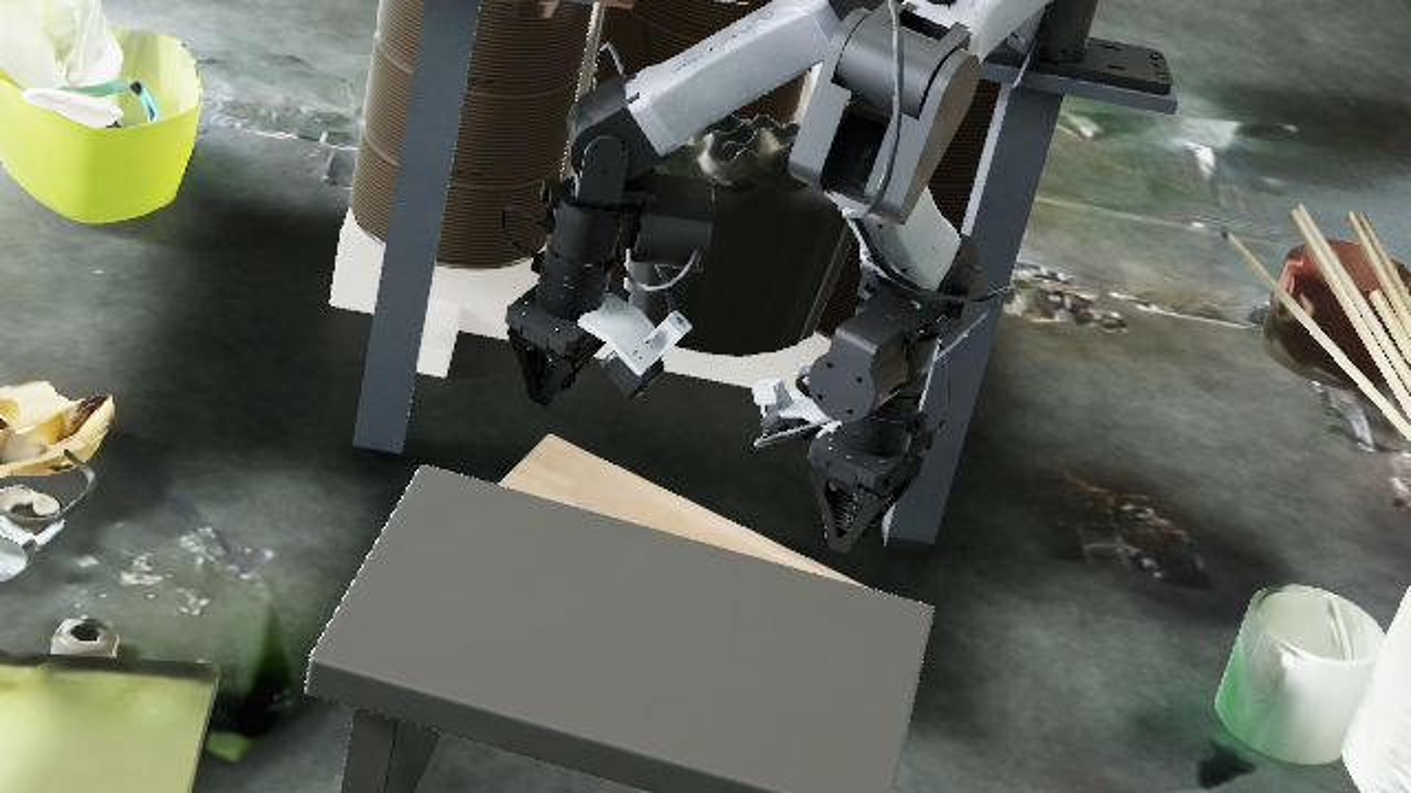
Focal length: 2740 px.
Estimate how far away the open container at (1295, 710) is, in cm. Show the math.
Actual size ≈ 14.7 cm
Edge pixels: (1267, 755), (1328, 592)
Size in pixels = √((1328 − 1267)² + (755 − 592)²) = 174 px
Depth = focal length × actual size / size in pixels = 2740 × 14.7 / 174 = 231.5 cm
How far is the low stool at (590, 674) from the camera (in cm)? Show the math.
Actual size ≈ 38.0 cm
Edge pixels: (333, 617), (903, 744)
Size in pixels = √((903 − 333)² + (744 − 617)²) = 584 px
Depth = focal length × actual size / size in pixels = 2740 × 38.0 / 584 = 178.3 cm
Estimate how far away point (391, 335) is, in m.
2.25
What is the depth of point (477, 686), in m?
1.75
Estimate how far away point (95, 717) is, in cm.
190.0
